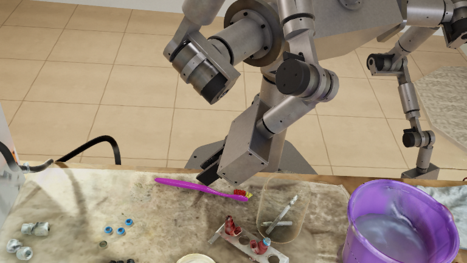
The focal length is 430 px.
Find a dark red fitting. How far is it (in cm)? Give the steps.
Position in the image: (230, 229)
Edges: (225, 220), (237, 235)
Size in the image = √((237 − 225)² + (235 − 220)²) = 19 px
Real size ≈ 3.4 cm
Distance = focal length × real size / size in the image = 430 × 3.4 / 19 = 76.9 cm
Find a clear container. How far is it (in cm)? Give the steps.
Position in the image: (276, 198)
Edges: (275, 242), (291, 171)
Size in the image = √((291 − 275)² + (242 − 171)²) = 73 px
Real size ≈ 13.2 cm
Distance = focal length × real size / size in the image = 430 × 13.2 / 73 = 77.8 cm
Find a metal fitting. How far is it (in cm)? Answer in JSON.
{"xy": [38, 226], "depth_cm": 74.8}
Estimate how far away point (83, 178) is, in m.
0.873
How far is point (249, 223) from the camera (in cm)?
82.4
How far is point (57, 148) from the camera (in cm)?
222.2
